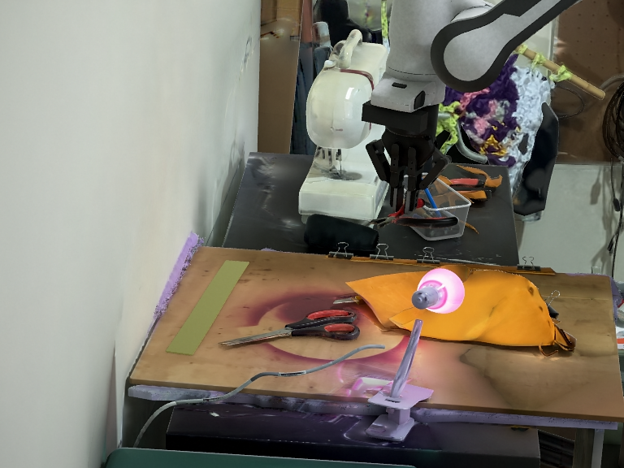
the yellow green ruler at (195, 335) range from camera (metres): 2.3
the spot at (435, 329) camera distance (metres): 2.4
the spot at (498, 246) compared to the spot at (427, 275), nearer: spot at (427, 275)
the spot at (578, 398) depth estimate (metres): 2.2
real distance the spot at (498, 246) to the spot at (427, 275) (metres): 0.6
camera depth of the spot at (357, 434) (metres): 2.2
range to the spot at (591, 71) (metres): 3.4
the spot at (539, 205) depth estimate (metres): 3.4
